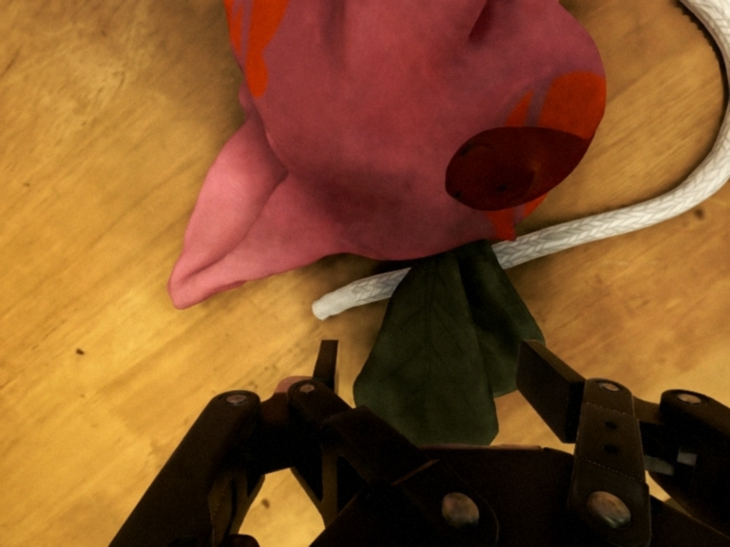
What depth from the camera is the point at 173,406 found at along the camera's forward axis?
8.85 inches

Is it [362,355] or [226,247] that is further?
[362,355]

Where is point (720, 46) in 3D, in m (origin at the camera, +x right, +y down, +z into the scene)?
(0.167, -0.106, 0.177)

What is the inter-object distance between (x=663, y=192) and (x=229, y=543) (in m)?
0.24

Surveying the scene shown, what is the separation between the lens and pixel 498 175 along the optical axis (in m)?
0.13

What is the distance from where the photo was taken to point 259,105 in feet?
0.43

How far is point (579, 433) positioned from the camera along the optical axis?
8.3cm

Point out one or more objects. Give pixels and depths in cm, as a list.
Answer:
- pink cloth (324,92): 12.0 cm

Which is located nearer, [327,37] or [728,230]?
[327,37]

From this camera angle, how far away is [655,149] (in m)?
0.19

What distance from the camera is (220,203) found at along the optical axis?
0.608ft

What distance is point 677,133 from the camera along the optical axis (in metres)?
0.19

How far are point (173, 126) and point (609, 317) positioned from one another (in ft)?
0.84

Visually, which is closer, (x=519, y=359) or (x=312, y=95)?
(x=312, y=95)

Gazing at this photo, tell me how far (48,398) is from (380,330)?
20.8cm

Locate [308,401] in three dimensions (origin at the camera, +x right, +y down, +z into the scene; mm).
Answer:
(-15, 34, 102)

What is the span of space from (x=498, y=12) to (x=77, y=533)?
1.188ft

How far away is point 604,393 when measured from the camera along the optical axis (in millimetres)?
107
